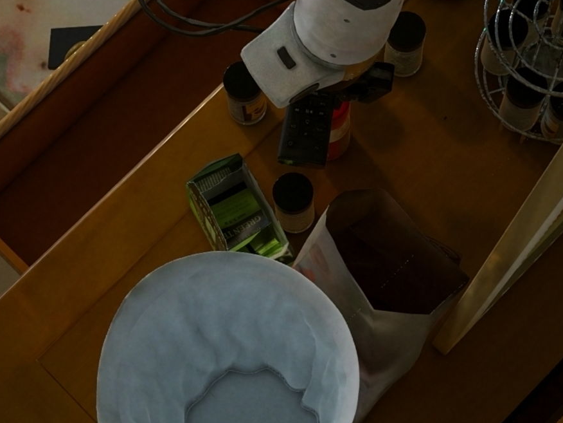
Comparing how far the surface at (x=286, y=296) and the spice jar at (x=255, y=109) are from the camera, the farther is the spice jar at (x=255, y=109).
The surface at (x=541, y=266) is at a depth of 1.75 m.
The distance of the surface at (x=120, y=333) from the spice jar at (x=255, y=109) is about 0.43 m.
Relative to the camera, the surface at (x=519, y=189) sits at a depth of 1.77 m.
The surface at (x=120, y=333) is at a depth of 1.42 m.
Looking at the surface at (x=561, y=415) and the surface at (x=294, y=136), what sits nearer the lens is the surface at (x=294, y=136).
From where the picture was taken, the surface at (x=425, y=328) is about 1.50 m away.
